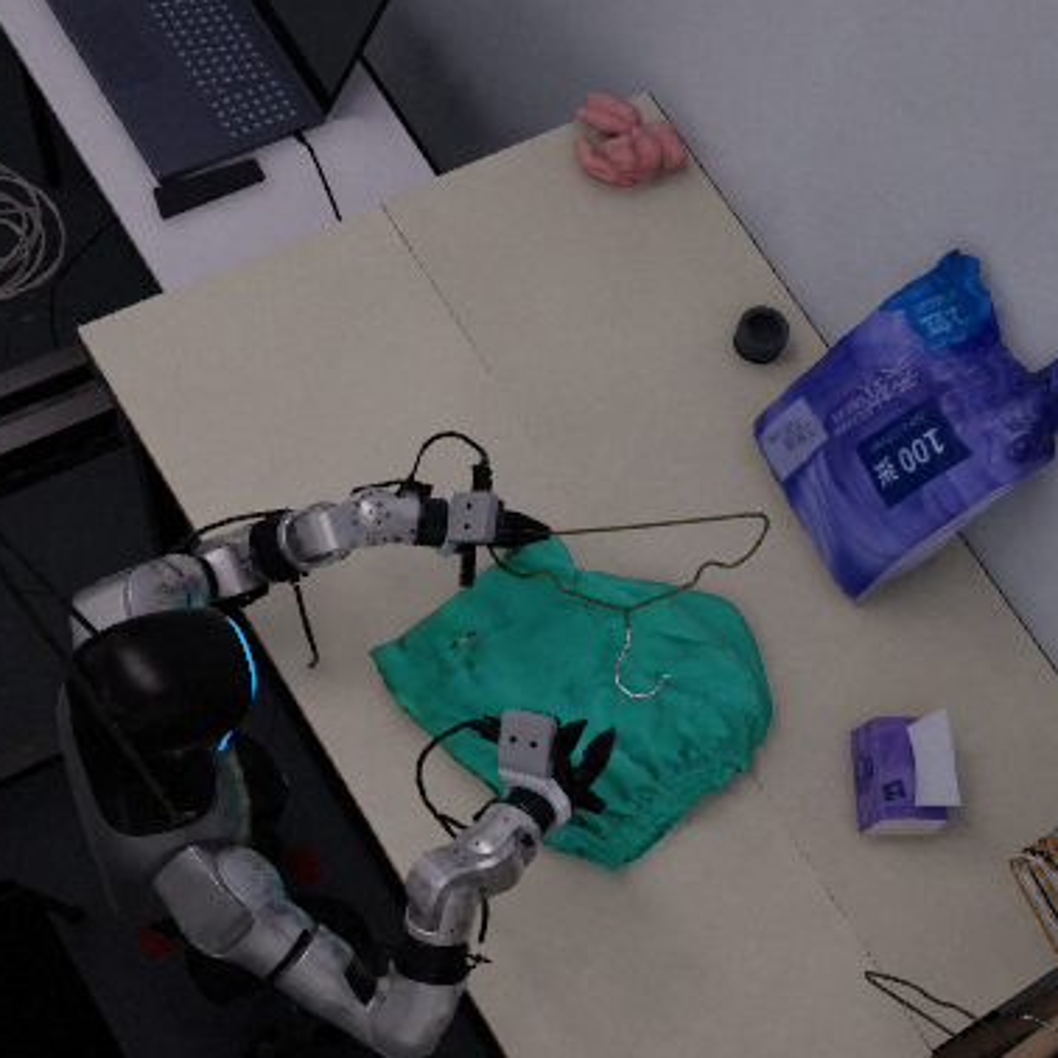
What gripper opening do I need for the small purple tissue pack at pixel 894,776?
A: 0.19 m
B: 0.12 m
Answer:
B: 0.12 m
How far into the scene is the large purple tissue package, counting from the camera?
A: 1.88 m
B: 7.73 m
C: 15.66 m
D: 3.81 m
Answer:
A: 1.88 m
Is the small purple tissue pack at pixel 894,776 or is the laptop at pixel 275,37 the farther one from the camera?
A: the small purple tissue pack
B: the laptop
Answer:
B: the laptop
